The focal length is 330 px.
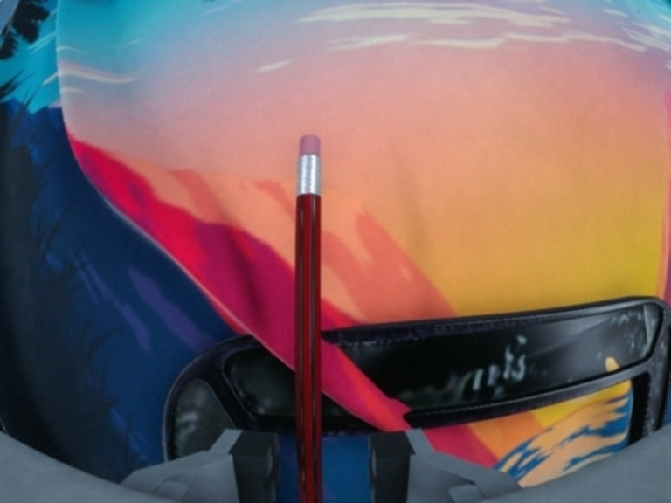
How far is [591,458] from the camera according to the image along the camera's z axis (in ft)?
0.424

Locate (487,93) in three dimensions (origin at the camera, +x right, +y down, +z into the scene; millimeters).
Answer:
(82, -85, 147)

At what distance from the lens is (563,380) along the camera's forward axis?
4.80 inches

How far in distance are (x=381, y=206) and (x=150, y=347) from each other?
0.127 meters

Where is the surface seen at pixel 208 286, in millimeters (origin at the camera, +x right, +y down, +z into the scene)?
(-45, 13, 109)

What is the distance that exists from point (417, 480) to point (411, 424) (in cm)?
5.6

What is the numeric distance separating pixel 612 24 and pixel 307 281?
0.326 meters

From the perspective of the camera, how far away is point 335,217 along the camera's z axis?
14.1 cm

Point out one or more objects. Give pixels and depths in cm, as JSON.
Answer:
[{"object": "pencil", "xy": [306, 237], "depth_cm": 9.0}]

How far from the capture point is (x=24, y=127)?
0.470 feet

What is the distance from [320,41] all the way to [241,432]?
6.95 inches

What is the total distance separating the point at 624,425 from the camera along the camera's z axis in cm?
12.0

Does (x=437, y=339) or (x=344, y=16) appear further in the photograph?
(x=344, y=16)

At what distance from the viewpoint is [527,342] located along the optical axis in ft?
0.400

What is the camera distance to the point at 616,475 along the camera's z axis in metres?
0.027

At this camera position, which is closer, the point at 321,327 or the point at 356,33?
the point at 321,327

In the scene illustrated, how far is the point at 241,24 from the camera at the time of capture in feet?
0.487
